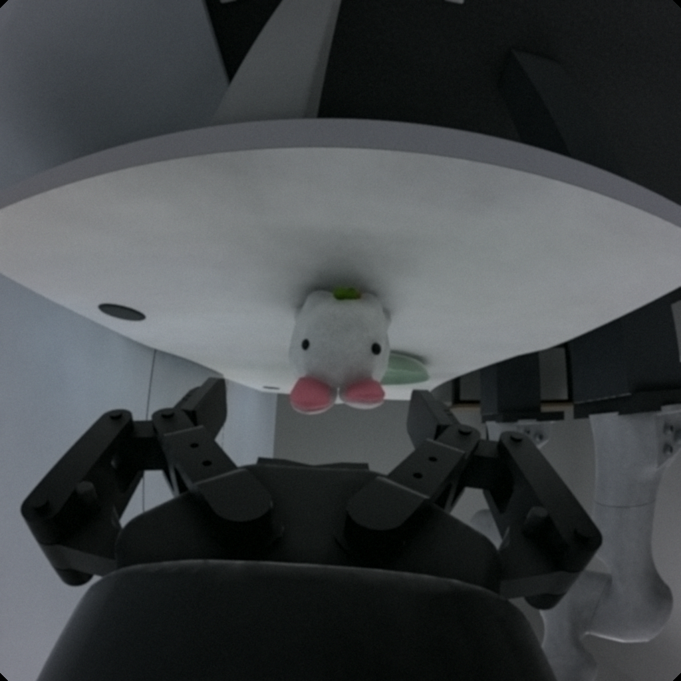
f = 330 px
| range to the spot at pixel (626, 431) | 12.6 in |
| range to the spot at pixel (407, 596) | 0.9 in |
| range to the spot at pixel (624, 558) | 10.5 in |
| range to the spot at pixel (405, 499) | 2.4 in |
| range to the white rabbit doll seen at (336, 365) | 7.5 in |
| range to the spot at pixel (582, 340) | 16.9 in |
